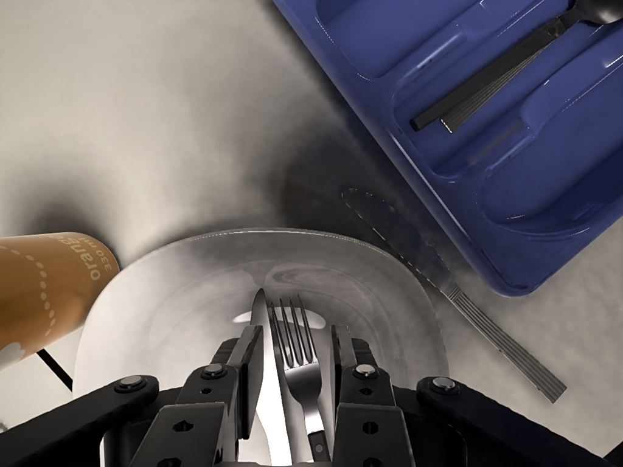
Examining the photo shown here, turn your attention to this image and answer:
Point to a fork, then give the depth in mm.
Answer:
(310, 379), 226 mm

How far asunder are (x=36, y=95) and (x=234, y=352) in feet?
0.709

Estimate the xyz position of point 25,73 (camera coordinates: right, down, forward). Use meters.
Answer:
(-0.173, -0.097, 0.211)

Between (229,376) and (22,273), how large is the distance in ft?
0.367

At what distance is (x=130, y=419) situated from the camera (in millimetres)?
79

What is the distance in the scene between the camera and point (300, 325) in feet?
0.748

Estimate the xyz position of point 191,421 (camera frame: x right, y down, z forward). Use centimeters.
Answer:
(-2.1, 3.3, 6.2)

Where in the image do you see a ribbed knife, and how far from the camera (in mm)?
(439, 277), 235 mm

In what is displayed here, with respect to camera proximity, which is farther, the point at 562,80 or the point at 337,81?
the point at 562,80

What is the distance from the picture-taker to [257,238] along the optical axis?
0.190 metres

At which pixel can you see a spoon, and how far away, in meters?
(608, 13), 0.230 meters

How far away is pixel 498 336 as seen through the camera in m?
0.240

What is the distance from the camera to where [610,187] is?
211 millimetres

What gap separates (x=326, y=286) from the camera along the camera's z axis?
217mm

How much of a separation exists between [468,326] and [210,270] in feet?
0.585

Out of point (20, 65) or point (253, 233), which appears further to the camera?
point (20, 65)

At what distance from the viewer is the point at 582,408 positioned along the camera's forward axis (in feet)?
0.832

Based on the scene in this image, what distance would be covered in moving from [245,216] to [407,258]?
0.111 meters

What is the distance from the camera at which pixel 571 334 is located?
250mm

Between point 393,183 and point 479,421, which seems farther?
point 393,183
